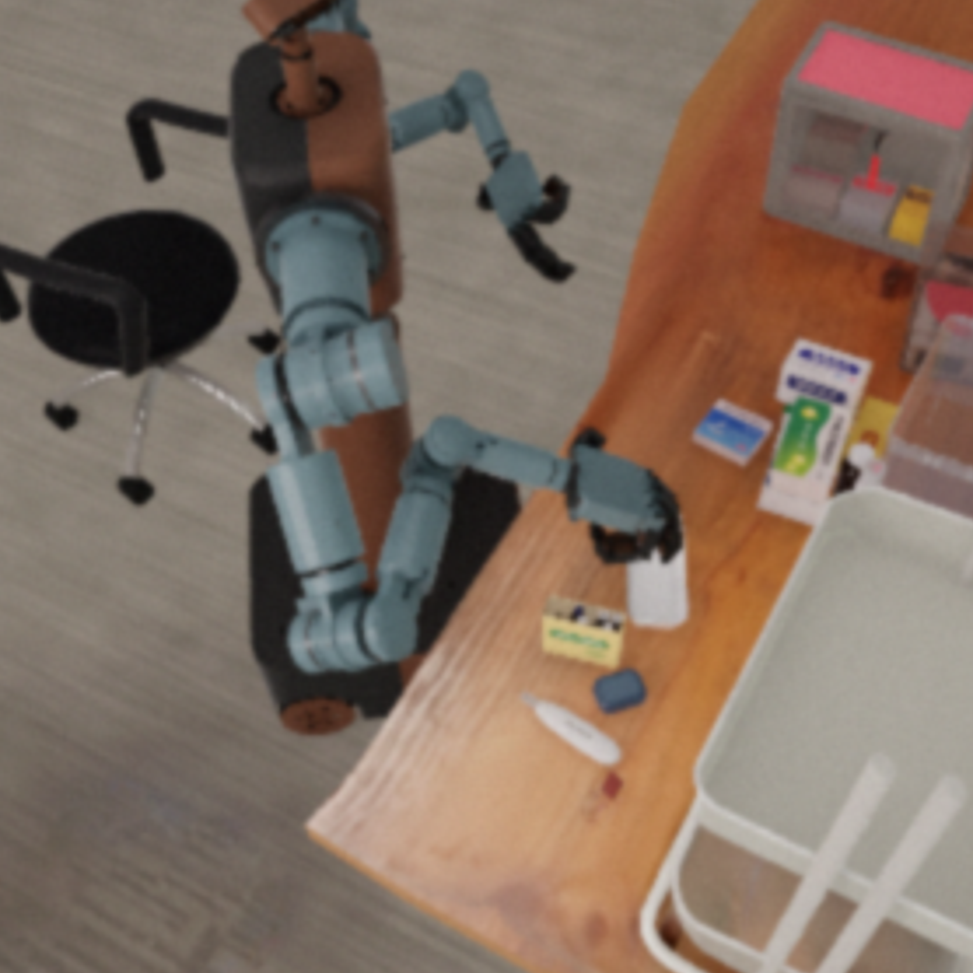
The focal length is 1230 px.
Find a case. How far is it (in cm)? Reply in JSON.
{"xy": [838, 148], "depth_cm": 195.1}
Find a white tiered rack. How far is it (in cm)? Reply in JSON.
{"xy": [869, 743], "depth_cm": 118.2}
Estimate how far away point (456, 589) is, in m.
2.261
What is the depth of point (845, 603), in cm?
127.6
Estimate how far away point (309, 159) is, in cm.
145.2
